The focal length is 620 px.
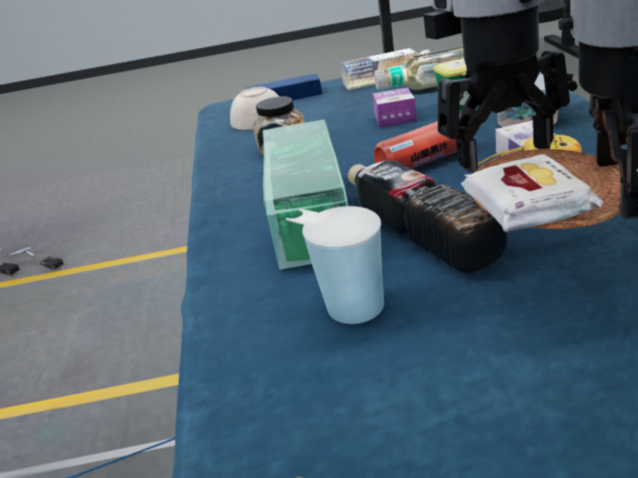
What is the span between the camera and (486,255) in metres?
0.677

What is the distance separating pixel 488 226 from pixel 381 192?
16.0 centimetres

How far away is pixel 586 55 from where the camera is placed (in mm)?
511

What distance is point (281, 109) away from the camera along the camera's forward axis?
1.047m

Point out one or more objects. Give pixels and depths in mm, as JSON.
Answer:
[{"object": "white snack packet", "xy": [528, 194], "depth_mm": 551}, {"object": "light blue cup", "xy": [341, 279], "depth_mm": 611}, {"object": "dark drink bottle", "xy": [395, 200], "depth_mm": 753}, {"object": "purple box", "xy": [385, 114], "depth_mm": 1109}]

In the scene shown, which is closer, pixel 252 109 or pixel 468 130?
pixel 468 130

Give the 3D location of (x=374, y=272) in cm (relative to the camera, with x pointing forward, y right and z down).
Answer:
(62.1, 5.6, 3.4)

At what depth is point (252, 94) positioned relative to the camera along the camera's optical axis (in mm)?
1233

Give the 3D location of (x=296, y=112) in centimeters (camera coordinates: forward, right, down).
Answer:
(107.7, -3.9, -22.2)

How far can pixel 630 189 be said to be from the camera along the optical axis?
51.8 centimetres

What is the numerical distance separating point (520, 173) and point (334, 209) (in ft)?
0.625

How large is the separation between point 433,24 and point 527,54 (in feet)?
0.365

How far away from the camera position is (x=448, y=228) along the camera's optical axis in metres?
0.675

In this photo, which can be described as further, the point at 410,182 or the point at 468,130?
the point at 410,182

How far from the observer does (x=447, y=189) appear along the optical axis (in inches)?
28.96

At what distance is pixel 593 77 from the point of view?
1.690 ft

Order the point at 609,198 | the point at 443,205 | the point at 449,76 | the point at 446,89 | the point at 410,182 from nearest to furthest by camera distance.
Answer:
1. the point at 609,198
2. the point at 446,89
3. the point at 443,205
4. the point at 410,182
5. the point at 449,76

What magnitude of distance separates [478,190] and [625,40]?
0.179 m
